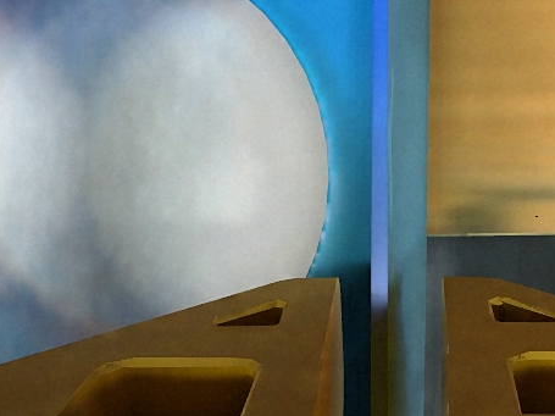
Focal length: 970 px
nearer of point <22, 179> and point <416, 156> - point <416, 156>
less depth (point <499, 317> vs point <306, 167>) - point <499, 317>
measured depth of point <520, 67> - 4.7 inches
greater camera distance (point <501, 64>, point <403, 184>) - point <501, 64>
point <22, 179> distance from point <416, 156> - 2.2 inches
